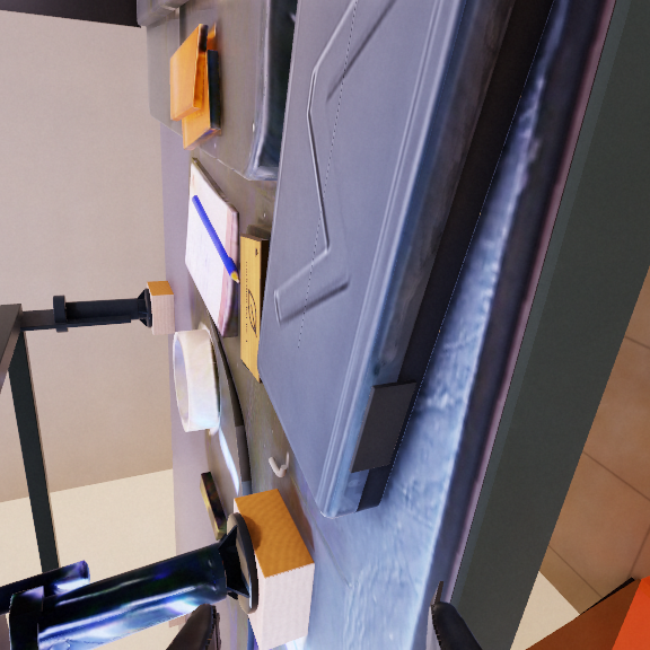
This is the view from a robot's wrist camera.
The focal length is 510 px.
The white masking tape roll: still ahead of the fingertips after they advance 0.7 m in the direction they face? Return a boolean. false
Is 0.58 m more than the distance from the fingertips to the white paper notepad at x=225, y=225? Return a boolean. true
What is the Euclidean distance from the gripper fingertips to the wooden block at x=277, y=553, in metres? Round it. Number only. 0.17
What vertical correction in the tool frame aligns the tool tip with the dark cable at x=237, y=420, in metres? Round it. down by 0.11
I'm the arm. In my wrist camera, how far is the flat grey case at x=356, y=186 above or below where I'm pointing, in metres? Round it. up by 0.07
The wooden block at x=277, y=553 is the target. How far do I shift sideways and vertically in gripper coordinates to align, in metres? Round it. left by 0.03; down by 0.12
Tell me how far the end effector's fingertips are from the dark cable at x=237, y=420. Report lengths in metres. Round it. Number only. 0.27
